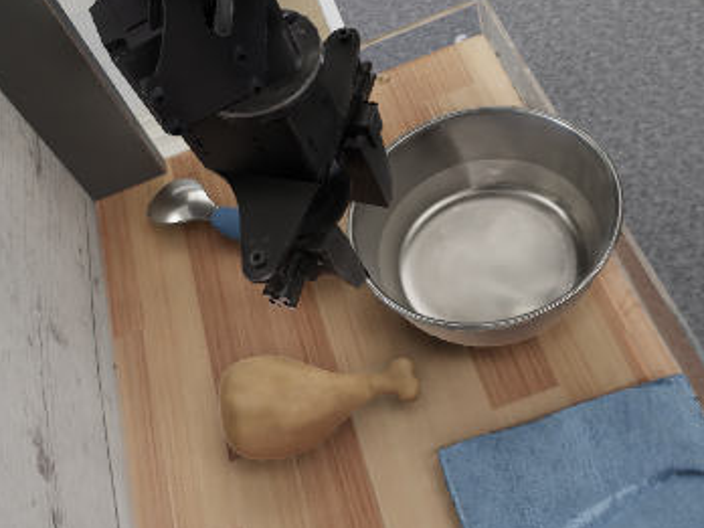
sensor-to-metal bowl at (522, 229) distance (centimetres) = 40.6
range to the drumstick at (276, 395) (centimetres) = 34.8
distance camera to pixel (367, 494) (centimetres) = 35.4
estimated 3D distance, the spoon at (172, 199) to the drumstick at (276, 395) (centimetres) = 15.7
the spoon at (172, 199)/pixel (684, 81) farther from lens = pixel (684, 81)
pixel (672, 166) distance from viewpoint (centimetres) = 111.5
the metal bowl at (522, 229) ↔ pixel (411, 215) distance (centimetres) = 5.6
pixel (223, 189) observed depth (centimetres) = 47.0
